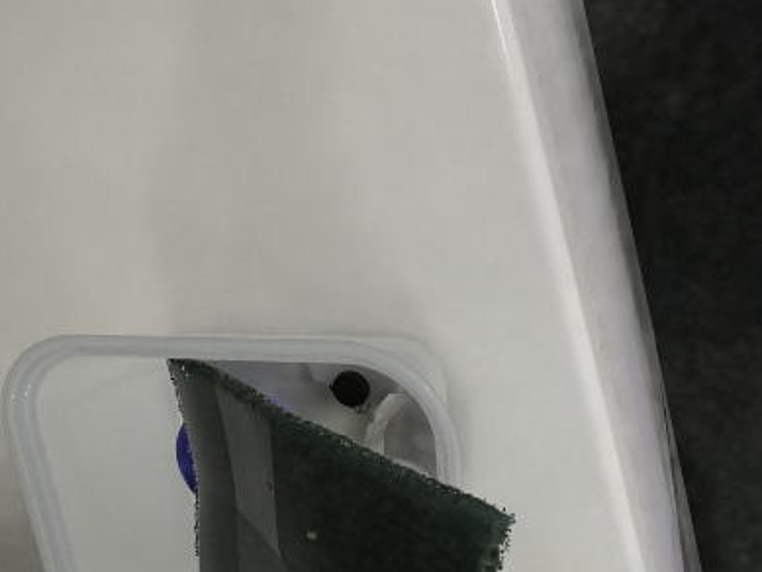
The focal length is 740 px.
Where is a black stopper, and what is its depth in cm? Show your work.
Position in the image: (349, 390)
Opposite edges: (333, 388), (370, 388)
Size in pixels = 370 - 333 = 37 px
True size: about 1.1 cm
Depth = focal length * true size / size in pixels = 740 * 1.1 / 37 = 22.0 cm
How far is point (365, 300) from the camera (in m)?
0.207
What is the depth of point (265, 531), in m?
0.178
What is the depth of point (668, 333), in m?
1.089
